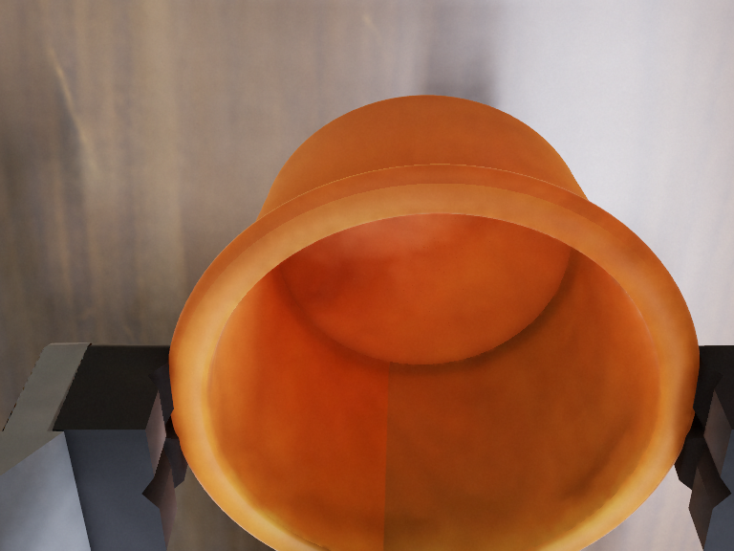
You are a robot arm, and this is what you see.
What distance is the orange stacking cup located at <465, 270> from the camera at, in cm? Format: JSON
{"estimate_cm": 14.8}
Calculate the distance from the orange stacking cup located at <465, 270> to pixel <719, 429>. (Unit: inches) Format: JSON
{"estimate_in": 2.0}
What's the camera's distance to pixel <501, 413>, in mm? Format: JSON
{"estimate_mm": 146}
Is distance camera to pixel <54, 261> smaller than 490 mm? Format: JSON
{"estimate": true}
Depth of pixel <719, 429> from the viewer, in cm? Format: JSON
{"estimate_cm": 10.5}
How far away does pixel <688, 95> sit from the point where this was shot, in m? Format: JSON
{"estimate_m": 0.230}
